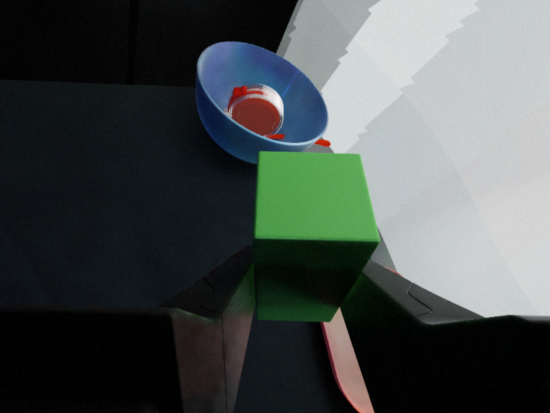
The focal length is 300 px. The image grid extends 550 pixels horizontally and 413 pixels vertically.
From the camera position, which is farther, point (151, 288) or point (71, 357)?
point (151, 288)

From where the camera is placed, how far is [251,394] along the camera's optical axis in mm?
226

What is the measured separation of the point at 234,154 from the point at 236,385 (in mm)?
252

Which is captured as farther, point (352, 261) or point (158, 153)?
point (158, 153)

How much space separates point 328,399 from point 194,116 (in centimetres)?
31.9

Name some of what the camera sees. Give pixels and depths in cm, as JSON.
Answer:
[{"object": "green block", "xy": [322, 258], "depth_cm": 7.3}]

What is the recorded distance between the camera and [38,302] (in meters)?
0.20

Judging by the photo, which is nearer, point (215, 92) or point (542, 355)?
point (542, 355)

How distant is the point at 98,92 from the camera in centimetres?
30.9

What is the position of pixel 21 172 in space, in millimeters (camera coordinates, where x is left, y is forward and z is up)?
(206, 236, 28)

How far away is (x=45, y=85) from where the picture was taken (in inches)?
11.26

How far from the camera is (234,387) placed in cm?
7.5

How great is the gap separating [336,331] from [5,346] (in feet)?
0.93

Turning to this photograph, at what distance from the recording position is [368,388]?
8.0 cm

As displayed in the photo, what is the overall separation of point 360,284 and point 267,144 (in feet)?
0.70

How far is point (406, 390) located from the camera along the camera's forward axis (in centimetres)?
6.2

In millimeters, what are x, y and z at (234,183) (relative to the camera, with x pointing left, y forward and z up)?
(45, 326, 26)

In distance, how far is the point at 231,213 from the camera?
0.30 m
